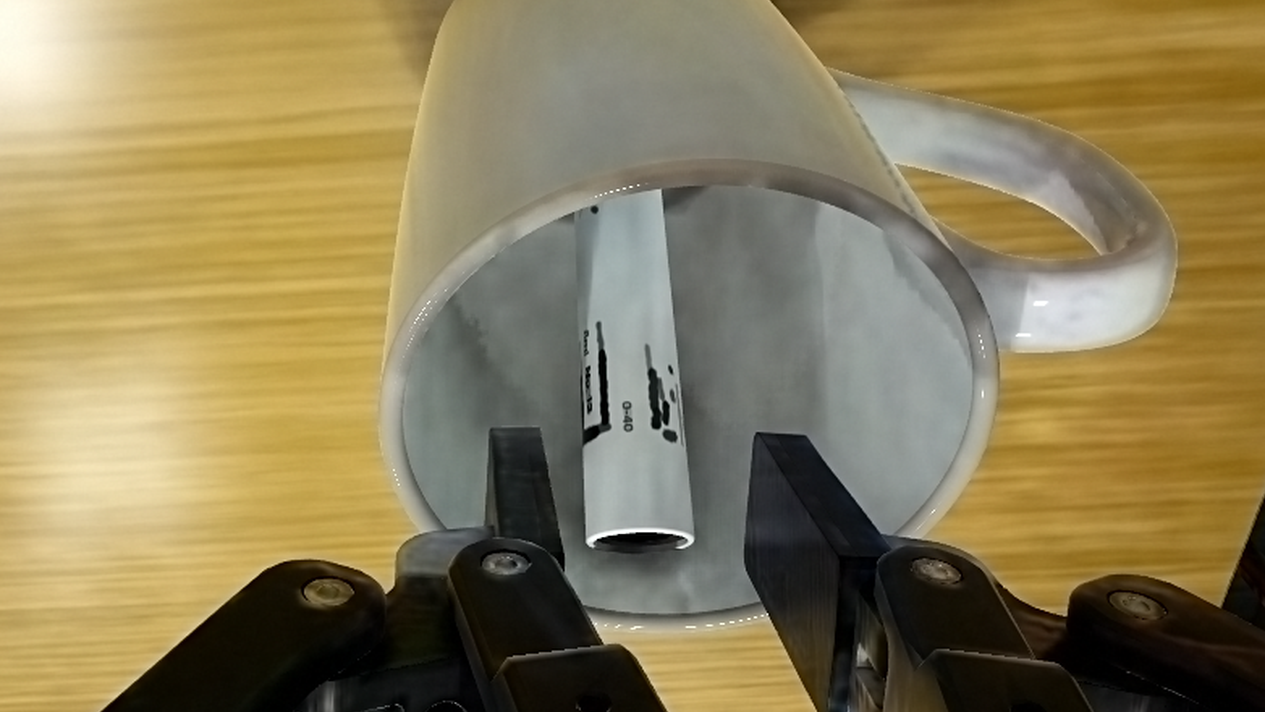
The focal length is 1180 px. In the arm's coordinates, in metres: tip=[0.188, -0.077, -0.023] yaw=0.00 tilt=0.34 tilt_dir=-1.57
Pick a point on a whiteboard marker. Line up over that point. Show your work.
Whiteboard marker: at (610, 322)
Going straight down, the gripper lands at: (605, 292)
Gap right in the picture ≈ 0.001 m
Gap up in the picture ≈ -0.002 m
Picture right, in the arm's axes = (cos(yaw), sin(yaw)) = (cos(0.00), sin(0.00)) = (1.000, 0.000)
Picture up, in the arm's axes = (-sin(yaw), cos(yaw)) = (0.000, 1.000)
Move = gap right · picture right + gap up · picture up = 0.001 · (1.000, 0.000) + (-0.002) · (0.000, 1.000) = (0.001, -0.002) m
Target = tip + move = (0.188, -0.077) + (0.001, -0.002) = (0.189, -0.079) m
Distance to move = √(0.001² + (-0.002)²) = 0.002 m
Already lined up (within 0.02 m)? 0.002 < 0.02, so yes
